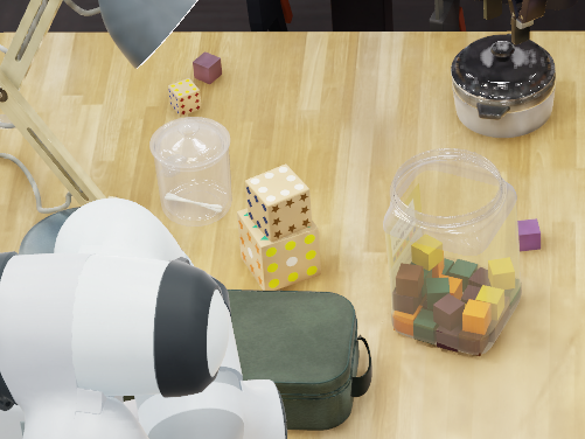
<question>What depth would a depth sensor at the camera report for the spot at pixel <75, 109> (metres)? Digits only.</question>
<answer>3.47</answer>
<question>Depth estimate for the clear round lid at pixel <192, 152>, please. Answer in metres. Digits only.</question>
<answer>3.22</answer>
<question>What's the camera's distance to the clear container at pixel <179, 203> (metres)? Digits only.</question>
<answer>3.26</answer>
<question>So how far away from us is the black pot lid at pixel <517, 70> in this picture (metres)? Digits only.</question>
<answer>3.35</answer>
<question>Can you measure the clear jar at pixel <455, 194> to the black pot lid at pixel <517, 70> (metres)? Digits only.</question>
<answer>0.29</answer>
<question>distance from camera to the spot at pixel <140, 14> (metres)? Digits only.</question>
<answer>2.86</answer>
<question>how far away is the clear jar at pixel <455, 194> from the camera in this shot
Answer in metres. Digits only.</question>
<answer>3.11</answer>
